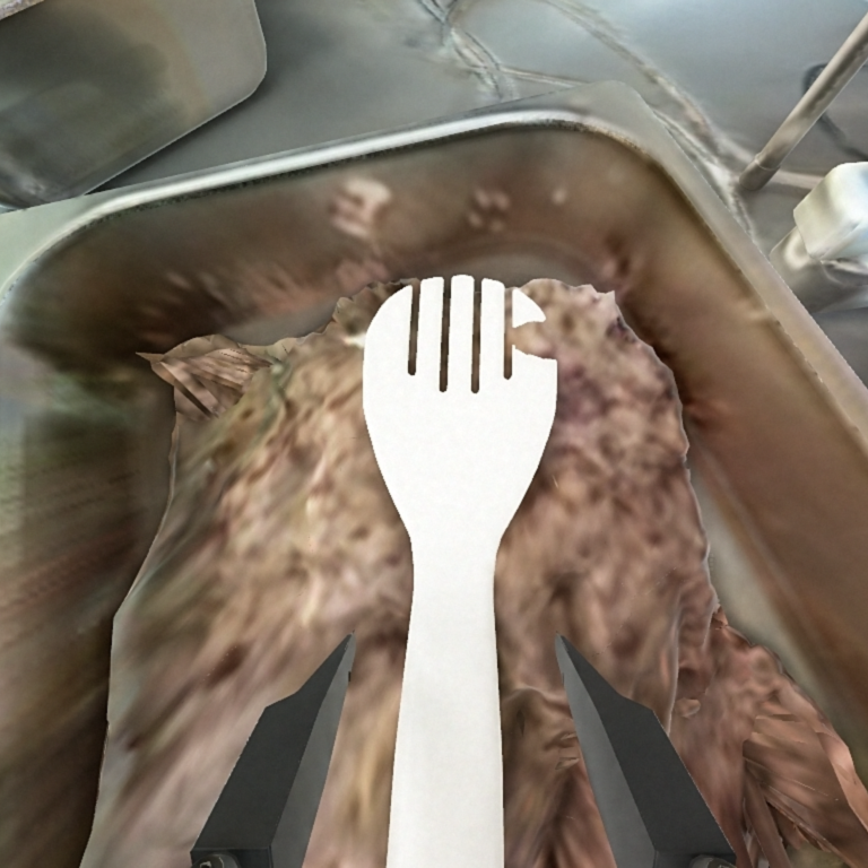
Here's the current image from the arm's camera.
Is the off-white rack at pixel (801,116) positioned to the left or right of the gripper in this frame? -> Right for the off-white rack at pixel (801,116).
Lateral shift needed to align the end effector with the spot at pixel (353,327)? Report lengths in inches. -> For the spot at pixel (353,327): 2.2 in left.
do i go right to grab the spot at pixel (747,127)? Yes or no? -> Yes
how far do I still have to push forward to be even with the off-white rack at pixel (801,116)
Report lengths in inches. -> Around 6.3 in forward.
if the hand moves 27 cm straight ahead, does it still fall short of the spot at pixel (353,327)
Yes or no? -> No
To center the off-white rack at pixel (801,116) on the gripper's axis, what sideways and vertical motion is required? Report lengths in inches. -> It's 8.4 in right and 9.0 in up in the gripper's frame.
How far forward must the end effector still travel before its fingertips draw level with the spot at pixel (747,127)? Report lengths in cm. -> Roughly 23.2 cm.
